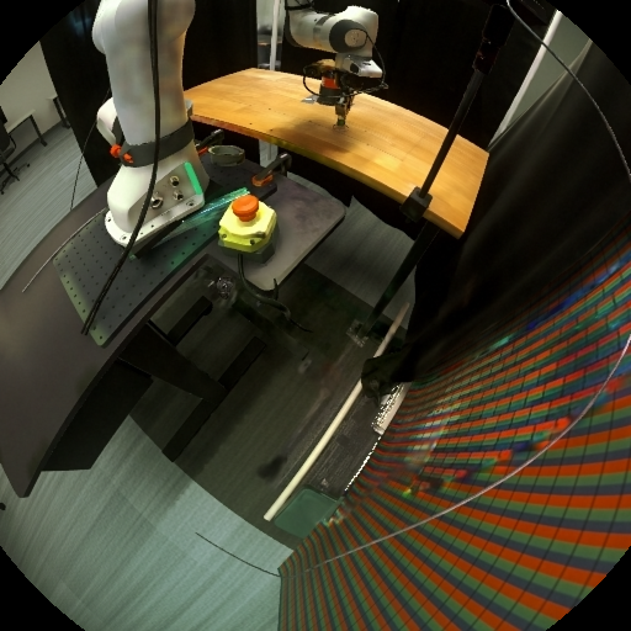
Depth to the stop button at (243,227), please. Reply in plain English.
The stop button at (243,227) appears at a camera distance of 38.3 cm.

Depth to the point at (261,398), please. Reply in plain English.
The point at (261,398) appears at a camera distance of 114.3 cm.

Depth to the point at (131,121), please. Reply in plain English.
The point at (131,121) appears at a camera distance of 24.7 cm.

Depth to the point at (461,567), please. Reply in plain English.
The point at (461,567) appears at a camera distance of 21.0 cm.

